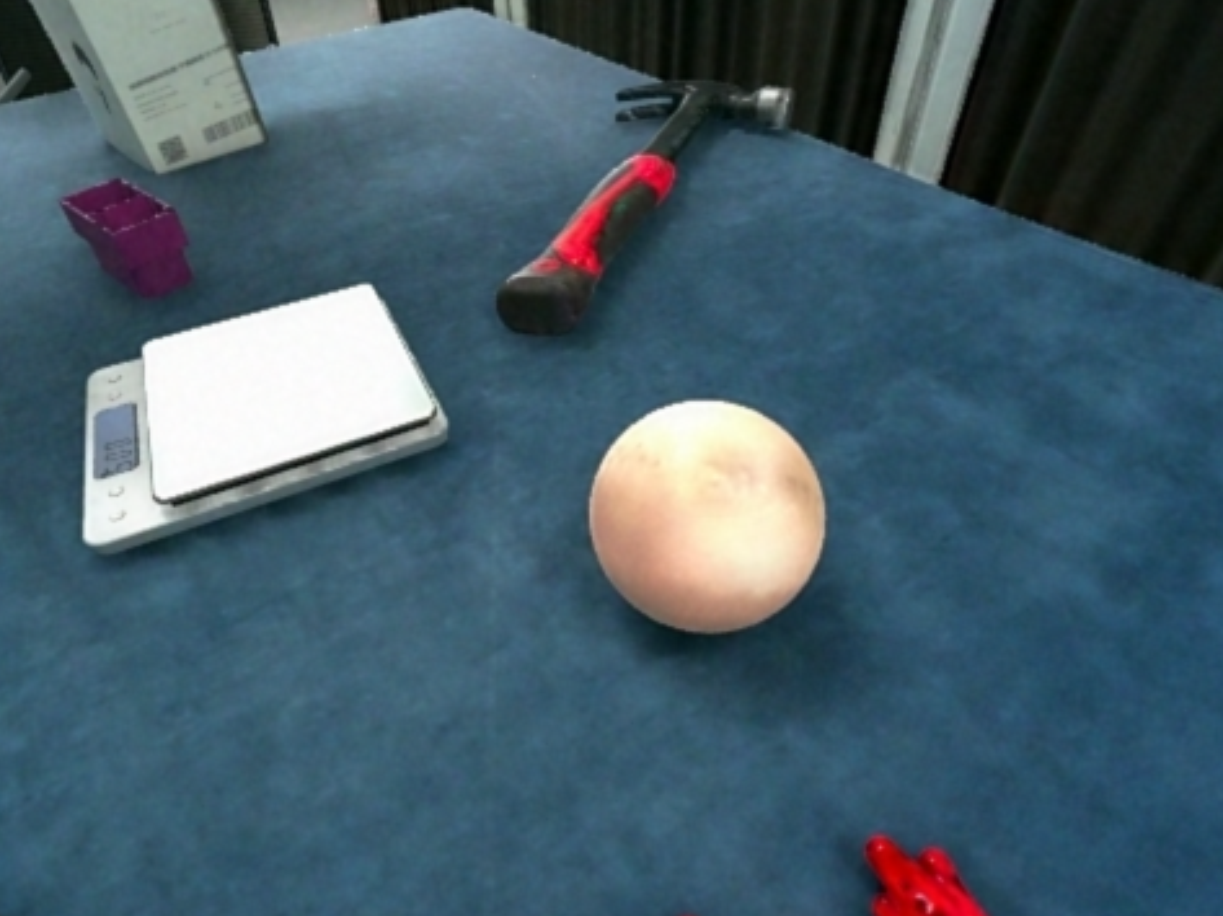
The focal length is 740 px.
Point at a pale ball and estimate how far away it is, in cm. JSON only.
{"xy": [691, 479], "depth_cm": 17.8}
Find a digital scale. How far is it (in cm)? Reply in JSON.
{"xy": [308, 407], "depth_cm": 27.0}
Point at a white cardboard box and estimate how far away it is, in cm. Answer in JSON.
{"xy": [182, 81], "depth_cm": 45.6}
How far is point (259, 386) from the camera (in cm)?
28.0
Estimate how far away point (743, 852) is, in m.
0.17
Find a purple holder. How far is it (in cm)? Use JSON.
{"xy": [143, 262], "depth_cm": 35.1}
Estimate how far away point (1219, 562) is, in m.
0.22
